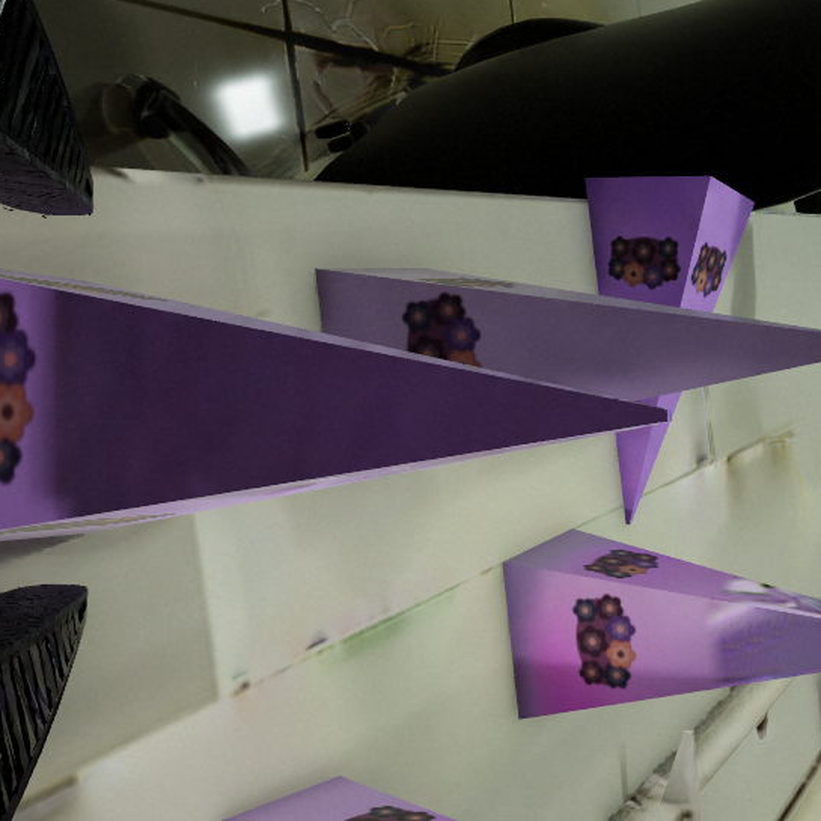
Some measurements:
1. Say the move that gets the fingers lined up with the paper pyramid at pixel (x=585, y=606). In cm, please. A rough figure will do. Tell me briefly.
Move 9 cm to the right and 7 cm down.
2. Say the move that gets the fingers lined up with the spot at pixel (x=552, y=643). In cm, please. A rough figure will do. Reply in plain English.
8 cm to the right and 9 cm down in the gripper's own frame.
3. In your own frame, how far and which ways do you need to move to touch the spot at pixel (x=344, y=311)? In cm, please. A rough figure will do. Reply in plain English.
To get to the spot at pixel (x=344, y=311): 2 cm to the right, 3 cm up and 12 cm forward.
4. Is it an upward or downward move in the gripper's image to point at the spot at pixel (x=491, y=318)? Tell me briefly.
Up, toward the spot at pixel (x=491, y=318).
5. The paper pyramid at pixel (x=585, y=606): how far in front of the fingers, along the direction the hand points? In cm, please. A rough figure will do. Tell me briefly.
19 cm more.
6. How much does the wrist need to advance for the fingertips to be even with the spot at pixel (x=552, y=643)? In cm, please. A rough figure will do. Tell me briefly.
20 cm.
